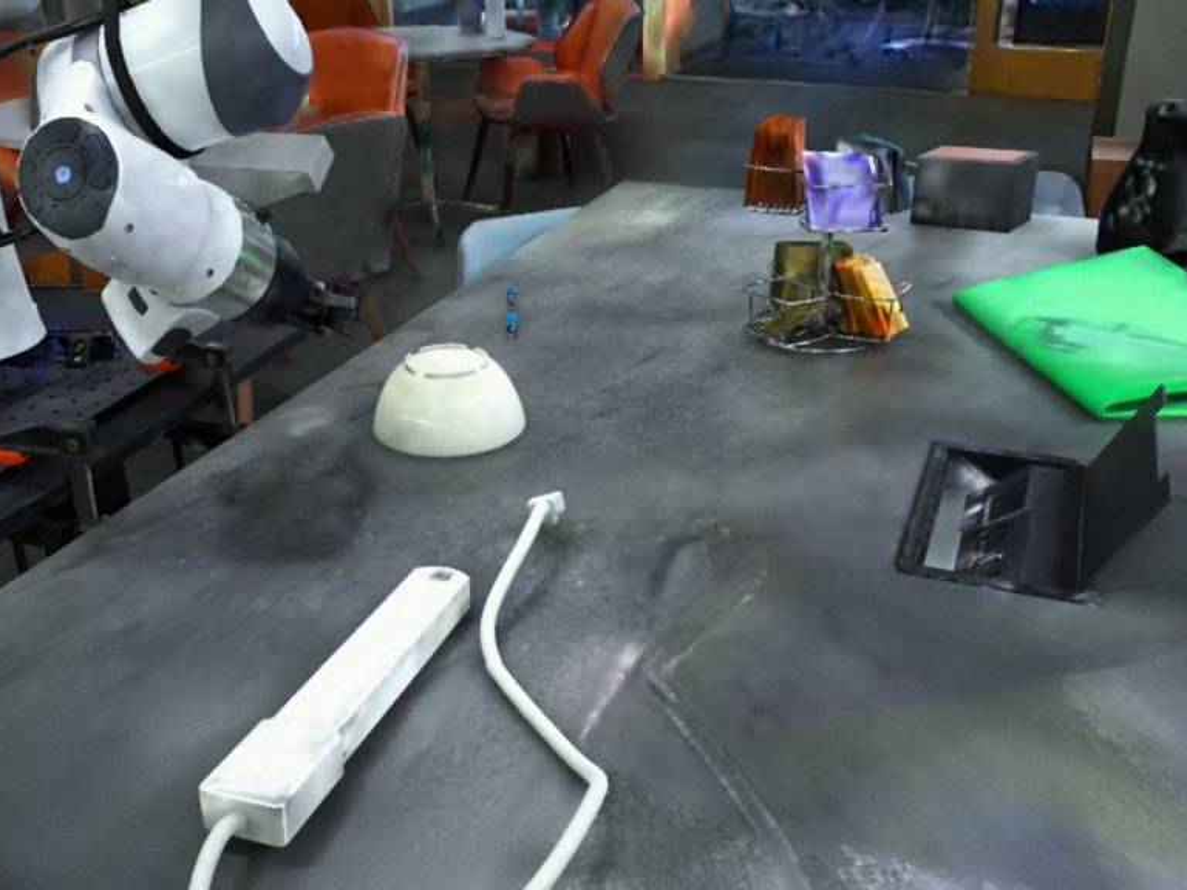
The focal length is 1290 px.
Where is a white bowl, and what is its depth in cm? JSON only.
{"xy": [424, 410], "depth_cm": 106.0}
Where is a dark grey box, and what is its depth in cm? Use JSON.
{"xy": [989, 200], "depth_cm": 163.6}
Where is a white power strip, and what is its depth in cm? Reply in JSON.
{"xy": [266, 785], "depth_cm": 63.9}
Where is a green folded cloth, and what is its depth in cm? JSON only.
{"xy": [1170, 325], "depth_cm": 122.0}
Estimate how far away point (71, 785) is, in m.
0.697
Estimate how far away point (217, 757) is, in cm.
71.6
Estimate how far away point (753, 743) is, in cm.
72.1
